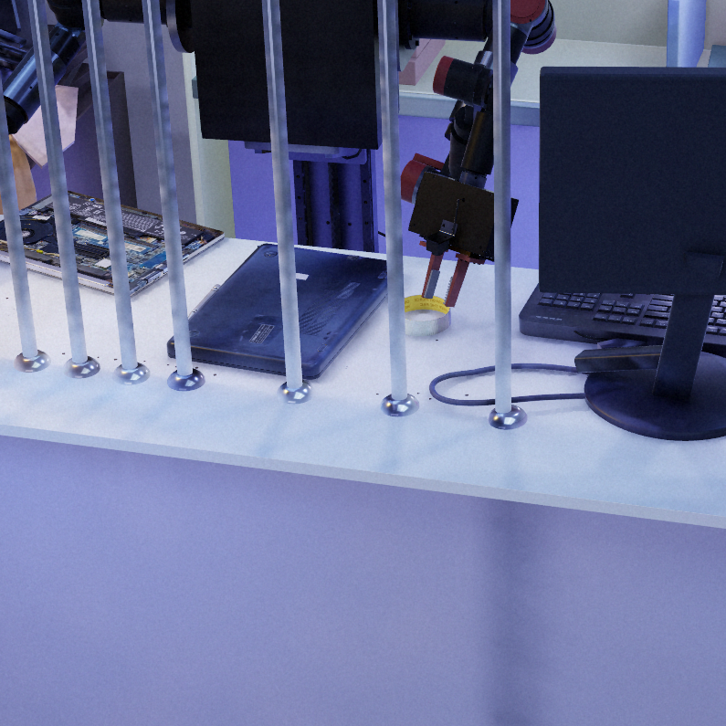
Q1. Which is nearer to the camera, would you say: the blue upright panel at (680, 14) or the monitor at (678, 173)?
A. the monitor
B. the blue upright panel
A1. A. the monitor

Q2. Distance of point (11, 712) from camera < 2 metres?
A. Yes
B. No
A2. B. No

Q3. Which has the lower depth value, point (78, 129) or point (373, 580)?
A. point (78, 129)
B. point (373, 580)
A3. B. point (373, 580)

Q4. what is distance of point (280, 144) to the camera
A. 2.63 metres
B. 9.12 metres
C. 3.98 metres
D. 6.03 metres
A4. A. 2.63 metres

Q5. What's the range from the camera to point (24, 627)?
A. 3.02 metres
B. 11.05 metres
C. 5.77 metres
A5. A. 3.02 metres

